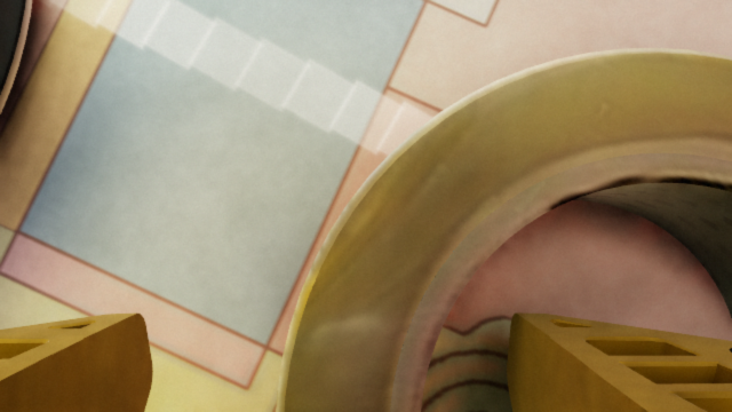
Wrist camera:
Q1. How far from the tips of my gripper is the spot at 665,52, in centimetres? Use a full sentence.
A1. The separation between the fingertips and the spot at 665,52 measures 7.1 cm.

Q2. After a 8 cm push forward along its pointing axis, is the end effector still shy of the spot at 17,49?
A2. No.

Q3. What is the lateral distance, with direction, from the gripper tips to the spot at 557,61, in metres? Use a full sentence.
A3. In the left-right direction, the spot at 557,61 is displaced from the claw by 0.036 m to the right.

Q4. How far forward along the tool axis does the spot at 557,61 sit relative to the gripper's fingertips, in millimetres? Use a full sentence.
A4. Only counting the approach direction, the spot at 557,61 is forward of the fingertip plane by 7 mm.

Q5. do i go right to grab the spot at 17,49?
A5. No.

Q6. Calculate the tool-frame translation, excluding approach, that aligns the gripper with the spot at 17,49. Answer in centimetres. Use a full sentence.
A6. Move the gripper 6.9 cm to the left and 4.4 cm up.

